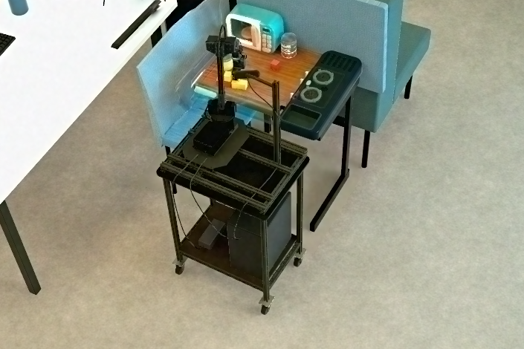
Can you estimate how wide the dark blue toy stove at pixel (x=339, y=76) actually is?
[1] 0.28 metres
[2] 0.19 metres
[2] 0.19 metres

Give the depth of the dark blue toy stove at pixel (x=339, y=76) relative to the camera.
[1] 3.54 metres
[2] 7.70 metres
[1] 3.54 metres

